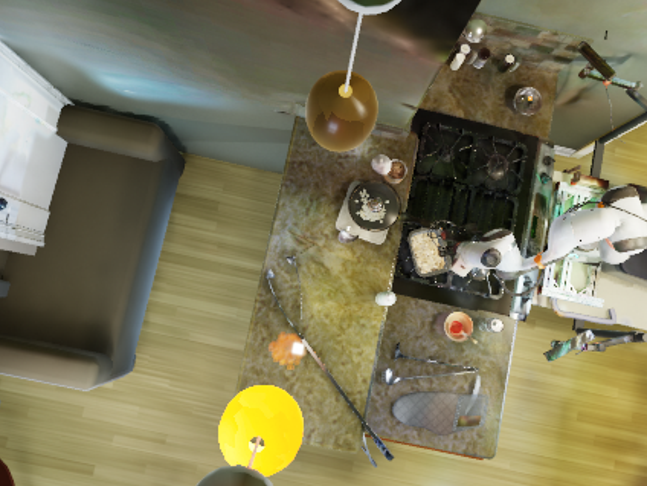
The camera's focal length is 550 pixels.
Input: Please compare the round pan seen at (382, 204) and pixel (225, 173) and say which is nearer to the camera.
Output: The round pan seen at (382, 204), by the look of it.
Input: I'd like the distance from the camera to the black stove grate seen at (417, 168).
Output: Its depth is about 2.28 meters.
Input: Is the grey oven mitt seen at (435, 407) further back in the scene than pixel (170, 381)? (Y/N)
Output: N.
